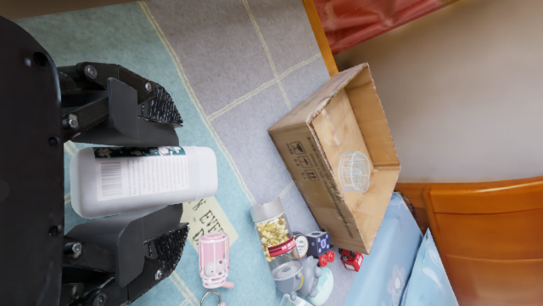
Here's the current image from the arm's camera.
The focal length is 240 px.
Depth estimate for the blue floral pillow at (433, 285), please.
97.6 cm

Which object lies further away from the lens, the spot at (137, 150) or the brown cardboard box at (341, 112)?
the brown cardboard box at (341, 112)

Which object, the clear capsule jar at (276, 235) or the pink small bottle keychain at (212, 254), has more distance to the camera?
the clear capsule jar

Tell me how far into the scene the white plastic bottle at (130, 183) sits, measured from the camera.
13.9 cm

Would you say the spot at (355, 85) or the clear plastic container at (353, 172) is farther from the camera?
the spot at (355, 85)

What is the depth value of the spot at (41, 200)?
6.0 cm

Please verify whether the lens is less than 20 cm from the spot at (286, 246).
no

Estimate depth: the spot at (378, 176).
53.3 cm

